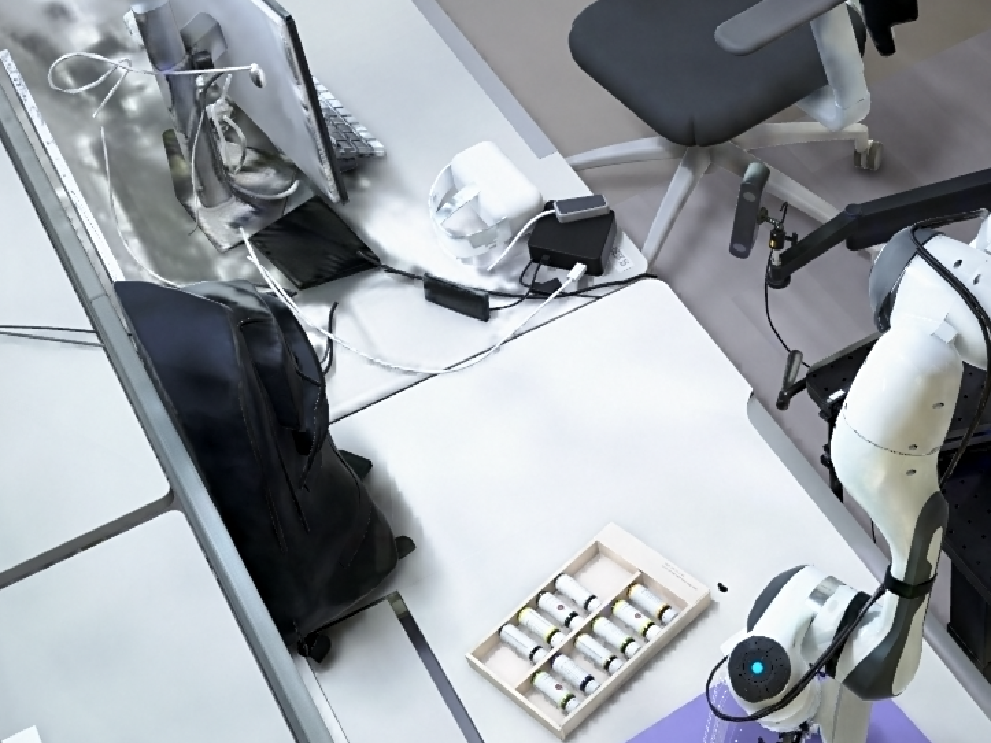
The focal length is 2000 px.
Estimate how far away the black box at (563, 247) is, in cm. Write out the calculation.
Actual size ≈ 13.2 cm
Edge pixels: (527, 249), (612, 245)
Apparent size = sqrt((612 - 527)^2 + (249 - 245)^2) = 85 px
Distance from the camera = focal length * actual size / apparent size = 2000 * 13.2 / 85 = 310.6 cm
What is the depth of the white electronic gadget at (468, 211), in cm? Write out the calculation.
Actual size ≈ 17.1 cm
Edge pixels: (438, 239), (518, 167)
Apparent size = sqrt((518 - 438)^2 + (239 - 167)^2) = 108 px
Distance from the camera = focal length * actual size / apparent size = 2000 * 17.1 / 108 = 316.7 cm
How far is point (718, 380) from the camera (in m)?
2.920
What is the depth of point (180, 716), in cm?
267.0
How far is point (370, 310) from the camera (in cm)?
312.8
